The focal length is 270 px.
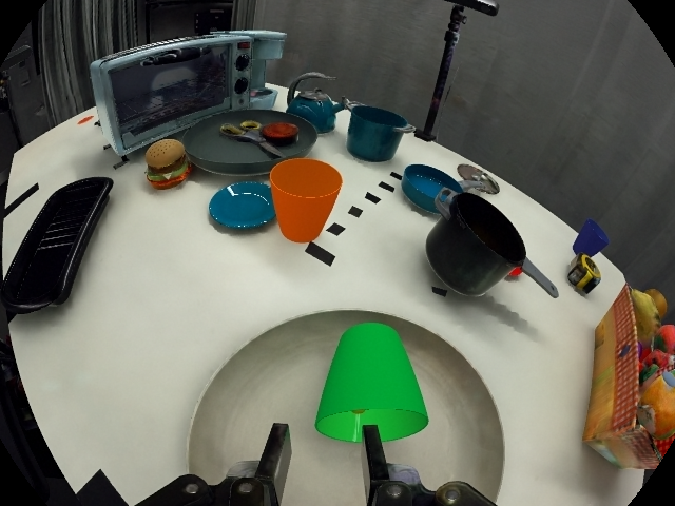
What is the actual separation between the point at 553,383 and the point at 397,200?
358 millimetres

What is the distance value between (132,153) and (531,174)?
116.9 centimetres

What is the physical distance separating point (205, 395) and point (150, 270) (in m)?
0.17

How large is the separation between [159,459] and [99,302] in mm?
180

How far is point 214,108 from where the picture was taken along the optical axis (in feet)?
1.50

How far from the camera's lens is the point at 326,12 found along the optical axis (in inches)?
29.97

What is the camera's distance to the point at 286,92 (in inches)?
29.15

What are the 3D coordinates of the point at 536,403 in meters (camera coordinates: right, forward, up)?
(0.233, 0.213, -0.176)

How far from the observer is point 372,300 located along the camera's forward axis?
27.9 centimetres

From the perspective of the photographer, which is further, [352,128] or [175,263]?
[352,128]

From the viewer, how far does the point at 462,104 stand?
29.68 inches

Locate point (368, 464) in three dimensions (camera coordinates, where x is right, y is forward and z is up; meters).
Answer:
(0.012, 0.077, -0.079)

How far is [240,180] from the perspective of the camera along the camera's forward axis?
0.38m

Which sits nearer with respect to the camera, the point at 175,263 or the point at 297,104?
the point at 175,263

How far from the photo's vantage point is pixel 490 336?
10.60 inches

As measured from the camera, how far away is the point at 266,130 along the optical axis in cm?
46.1

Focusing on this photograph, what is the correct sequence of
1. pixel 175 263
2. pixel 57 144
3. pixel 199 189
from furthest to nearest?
1. pixel 57 144
2. pixel 199 189
3. pixel 175 263
